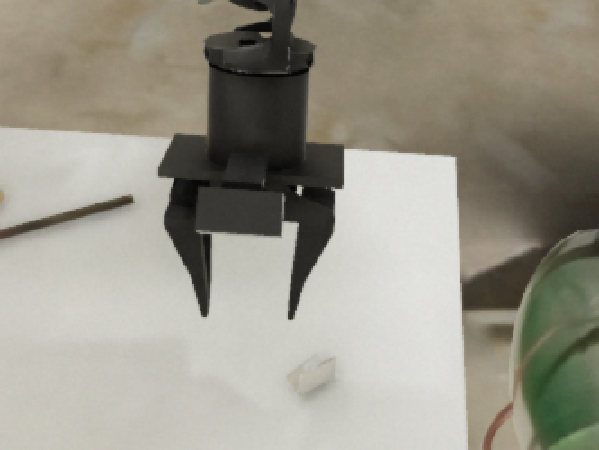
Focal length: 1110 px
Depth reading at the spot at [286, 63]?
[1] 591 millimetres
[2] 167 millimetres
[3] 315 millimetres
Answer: [1] 591 millimetres
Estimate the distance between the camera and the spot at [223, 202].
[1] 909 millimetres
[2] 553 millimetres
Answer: [2] 553 millimetres
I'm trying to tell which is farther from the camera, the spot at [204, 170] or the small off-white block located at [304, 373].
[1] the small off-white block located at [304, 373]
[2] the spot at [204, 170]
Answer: [1] the small off-white block located at [304, 373]
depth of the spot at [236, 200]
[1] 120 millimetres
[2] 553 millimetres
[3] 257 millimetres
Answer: [2] 553 millimetres
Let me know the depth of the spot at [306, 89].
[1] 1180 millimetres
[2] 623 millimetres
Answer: [2] 623 millimetres
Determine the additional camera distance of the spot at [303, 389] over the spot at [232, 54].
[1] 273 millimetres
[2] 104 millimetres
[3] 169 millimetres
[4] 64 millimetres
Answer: [3] 169 millimetres
